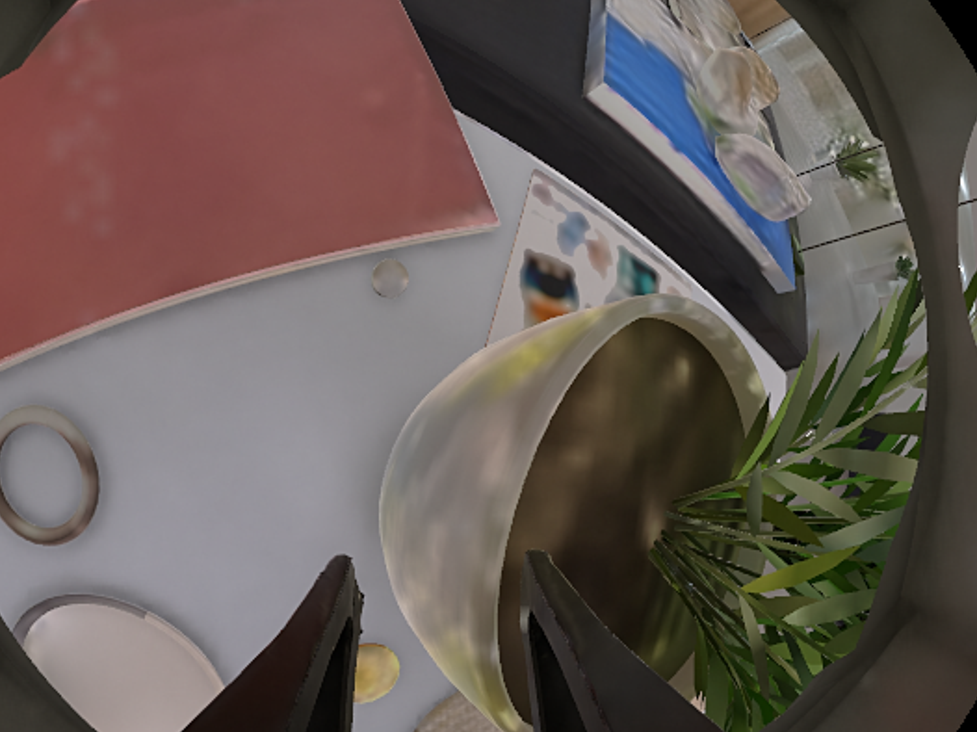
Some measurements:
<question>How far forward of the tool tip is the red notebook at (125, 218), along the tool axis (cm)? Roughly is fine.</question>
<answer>~13 centimetres</answer>
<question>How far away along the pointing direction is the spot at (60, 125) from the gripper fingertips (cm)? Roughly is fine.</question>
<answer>~15 centimetres</answer>
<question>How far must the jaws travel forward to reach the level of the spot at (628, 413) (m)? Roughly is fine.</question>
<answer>~0.05 metres</answer>
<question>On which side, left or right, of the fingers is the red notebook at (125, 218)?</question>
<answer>left</answer>
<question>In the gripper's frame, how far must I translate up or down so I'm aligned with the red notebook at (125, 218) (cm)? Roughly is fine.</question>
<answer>up 8 centimetres</answer>
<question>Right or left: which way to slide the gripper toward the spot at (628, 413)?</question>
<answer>right</answer>
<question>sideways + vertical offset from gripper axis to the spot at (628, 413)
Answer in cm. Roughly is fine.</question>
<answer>right 7 centimetres and up 1 centimetre</answer>
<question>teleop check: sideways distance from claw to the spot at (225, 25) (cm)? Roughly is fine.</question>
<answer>left 13 centimetres</answer>
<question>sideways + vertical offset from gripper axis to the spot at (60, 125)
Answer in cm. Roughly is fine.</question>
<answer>left 21 centimetres and up 14 centimetres</answer>
